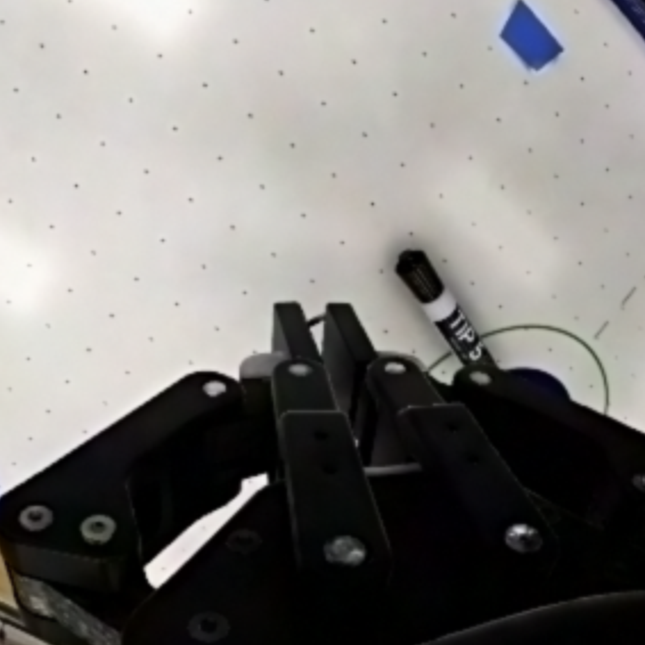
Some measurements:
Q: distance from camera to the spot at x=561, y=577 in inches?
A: Roughly 3.2 in from the viewpoint.
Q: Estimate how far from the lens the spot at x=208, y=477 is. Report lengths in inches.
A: Maybe 4.9 in.
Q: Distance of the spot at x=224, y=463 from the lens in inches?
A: I'd say 5.0 in.
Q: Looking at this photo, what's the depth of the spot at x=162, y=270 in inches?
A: The spot at x=162, y=270 sits about 12.0 in away.
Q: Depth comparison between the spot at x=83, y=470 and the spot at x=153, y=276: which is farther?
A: Looks like the spot at x=153, y=276.
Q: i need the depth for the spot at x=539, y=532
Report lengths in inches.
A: 3.2 in or so.
